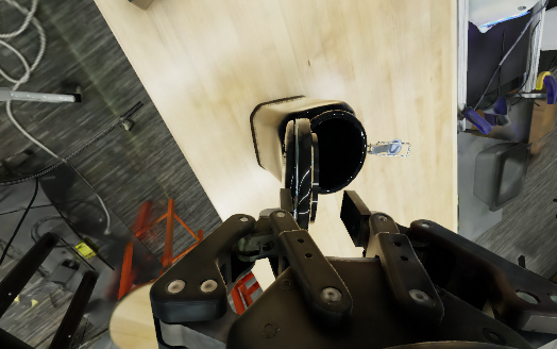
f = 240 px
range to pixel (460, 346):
3.6 centimeters
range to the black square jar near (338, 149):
38.8 centimeters
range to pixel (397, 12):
45.1 centimeters
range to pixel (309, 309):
7.0 centimeters
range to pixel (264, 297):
7.4 centimeters
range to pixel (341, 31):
42.3 centimeters
